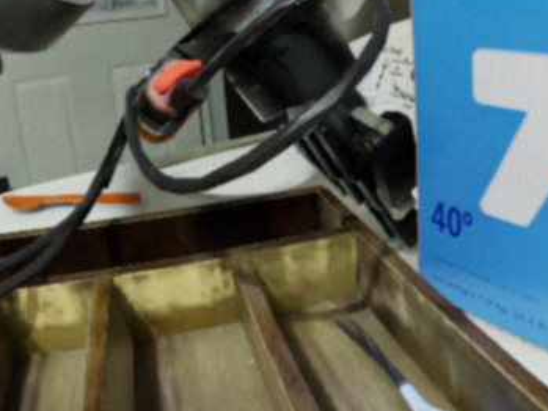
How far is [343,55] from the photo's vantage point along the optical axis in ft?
0.848

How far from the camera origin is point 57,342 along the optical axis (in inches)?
9.09

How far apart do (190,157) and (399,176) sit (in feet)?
1.222

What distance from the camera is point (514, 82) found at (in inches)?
6.82

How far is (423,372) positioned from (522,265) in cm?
7.0

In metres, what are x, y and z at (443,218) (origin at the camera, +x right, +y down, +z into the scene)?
(0.090, 0.008, 0.237)

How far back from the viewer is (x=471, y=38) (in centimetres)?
18.5

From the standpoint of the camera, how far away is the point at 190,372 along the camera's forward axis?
8.56 inches

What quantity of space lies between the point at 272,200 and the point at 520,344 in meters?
0.177

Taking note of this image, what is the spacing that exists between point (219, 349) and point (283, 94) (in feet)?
0.469

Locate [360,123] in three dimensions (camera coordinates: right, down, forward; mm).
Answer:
(48, -46, 253)

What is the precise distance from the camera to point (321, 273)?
0.255m

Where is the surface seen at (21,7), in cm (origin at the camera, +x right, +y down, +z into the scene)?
(-11.3, -7.8, 16.8)

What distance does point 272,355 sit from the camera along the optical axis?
0.542 ft

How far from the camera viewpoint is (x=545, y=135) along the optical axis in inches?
6.62

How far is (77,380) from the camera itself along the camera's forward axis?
0.212 meters
